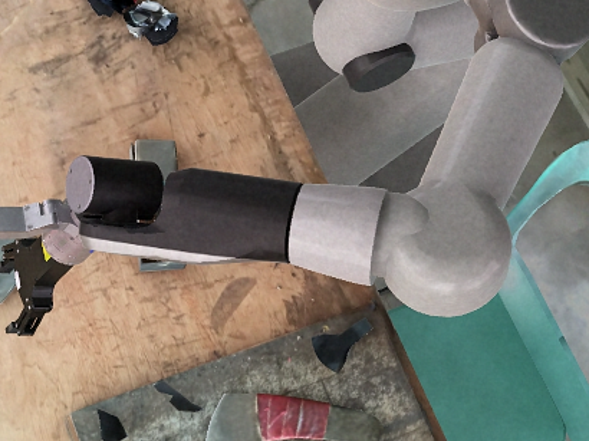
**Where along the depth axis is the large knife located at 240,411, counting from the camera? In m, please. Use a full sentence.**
From the lens, the large knife located at 240,411 is about 1.49 m away.

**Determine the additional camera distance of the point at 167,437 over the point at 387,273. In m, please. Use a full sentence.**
From the viewpoint, the point at 167,437 is farther than the point at 387,273 by approximately 0.35 m.

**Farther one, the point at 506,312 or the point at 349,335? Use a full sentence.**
Of the pair the point at 506,312 and the point at 349,335, the one farther out is the point at 506,312.

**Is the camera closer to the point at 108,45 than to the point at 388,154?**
Yes.

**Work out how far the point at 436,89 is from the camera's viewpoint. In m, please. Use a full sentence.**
The point at 436,89 has a depth from the camera of 1.91 m.

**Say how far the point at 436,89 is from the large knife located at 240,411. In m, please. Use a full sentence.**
The distance separating the point at 436,89 and the large knife located at 240,411 is roughly 0.68 m.

